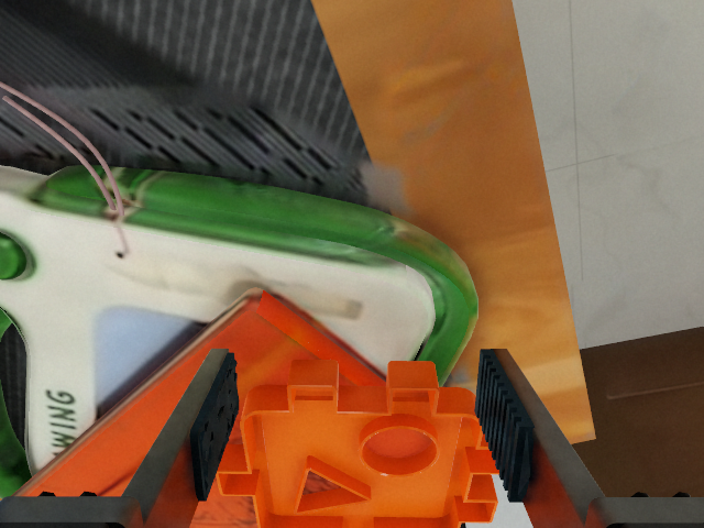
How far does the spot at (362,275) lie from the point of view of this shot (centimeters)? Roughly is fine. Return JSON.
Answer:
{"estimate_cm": 18}
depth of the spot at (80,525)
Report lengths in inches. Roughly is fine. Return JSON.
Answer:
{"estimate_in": 3}
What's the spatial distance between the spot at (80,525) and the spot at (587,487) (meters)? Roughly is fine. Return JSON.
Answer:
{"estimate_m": 0.10}
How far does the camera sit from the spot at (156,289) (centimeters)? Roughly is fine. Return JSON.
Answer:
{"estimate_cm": 19}
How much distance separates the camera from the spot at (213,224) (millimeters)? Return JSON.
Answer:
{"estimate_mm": 183}
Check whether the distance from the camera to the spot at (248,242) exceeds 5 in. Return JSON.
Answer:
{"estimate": true}
